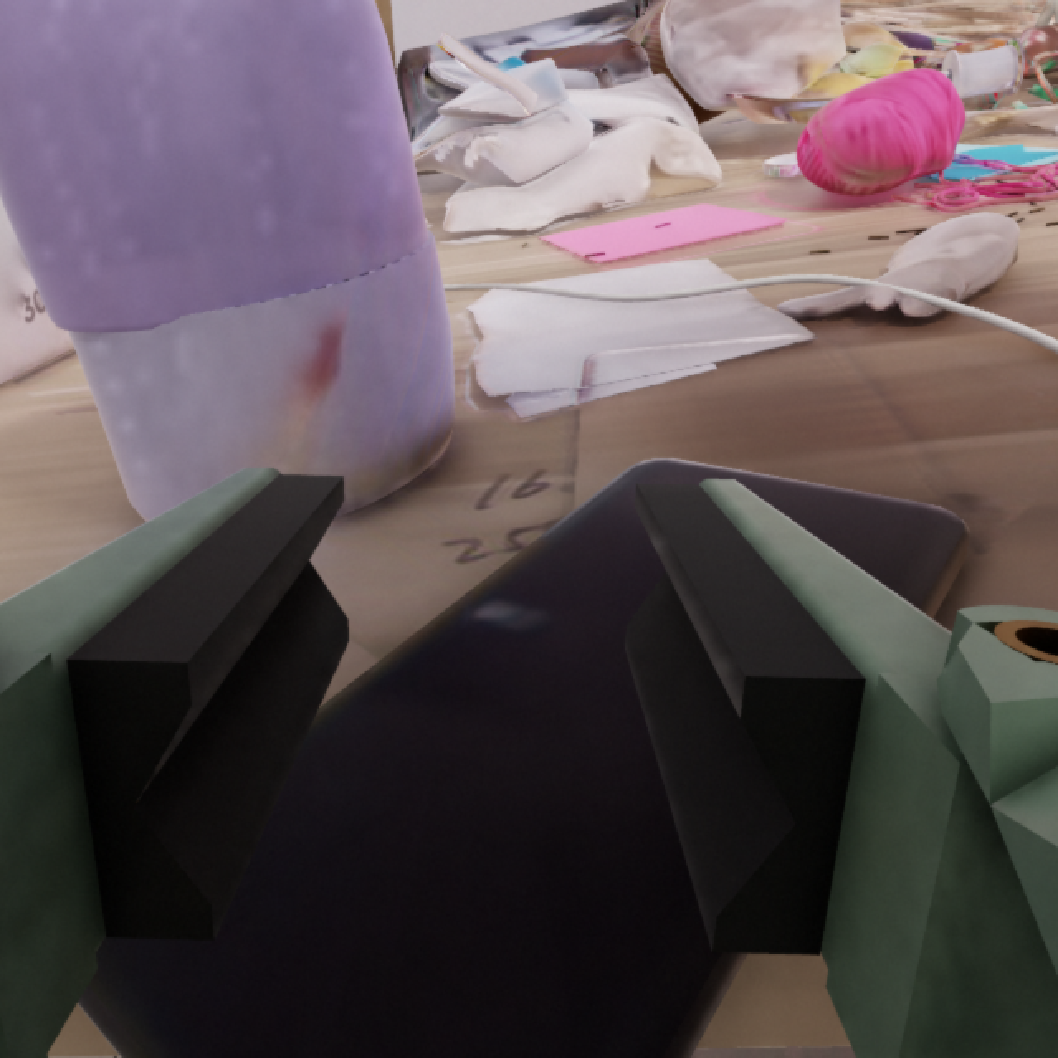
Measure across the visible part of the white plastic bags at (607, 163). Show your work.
Actual size ≈ 23.4 cm
Edges: (426, 127), (718, 185)
Size in pixels = √((718 - 426)² + (185 - 127)²) = 298 px
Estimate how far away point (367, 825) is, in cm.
12.3
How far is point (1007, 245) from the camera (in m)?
0.318
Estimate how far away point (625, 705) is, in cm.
13.8
